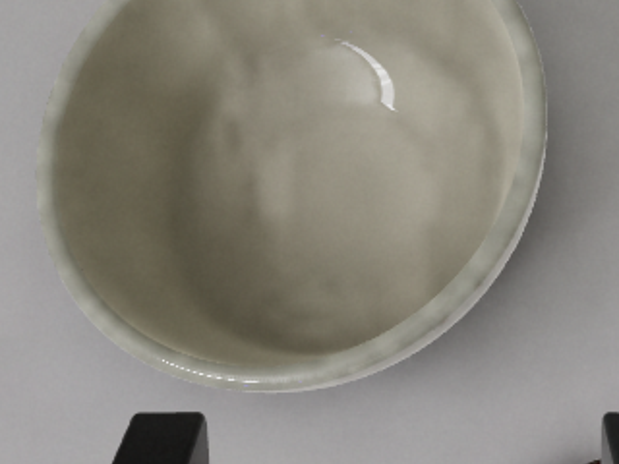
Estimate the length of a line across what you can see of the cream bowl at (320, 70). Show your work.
Actual span ≈ 13.0 cm
Edges: (39, 145), (545, 145)
Span in the image = 545 - 39 = 506 px
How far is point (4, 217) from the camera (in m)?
0.40
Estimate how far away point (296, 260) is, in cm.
36.9
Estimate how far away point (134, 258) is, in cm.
34.8
